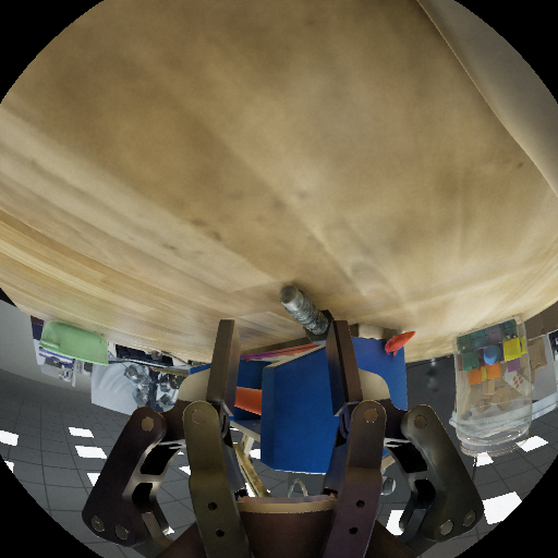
Along the viewing direction, how far away is the grey bolt at (318, 332), in mm?
119 mm
Identify whichever of the clear jar at (483, 401) and the light green bowl at (95, 352) lies farther from the camera.
the light green bowl
What depth would a depth sensor at the camera report for pixel (68, 275), in mm?
89 mm
How far is the clear jar at (483, 401) to pixel (105, 262), in mm?
393 mm
Give me the range from the camera to pixel (444, 286). (in mm)
94 mm
how far away is pixel (105, 262) from the camera in this shot
(in mm)
77 mm
Compare the depth of pixel (110, 130) and pixel (354, 403). Which is farther?
pixel (354, 403)
